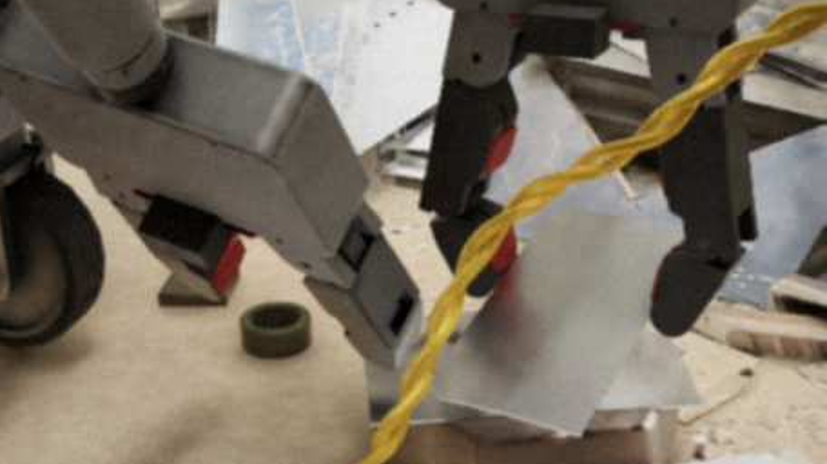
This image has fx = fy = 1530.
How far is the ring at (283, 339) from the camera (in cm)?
112.6
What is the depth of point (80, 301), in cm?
110.3
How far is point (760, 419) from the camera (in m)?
1.00
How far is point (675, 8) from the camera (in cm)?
80.7
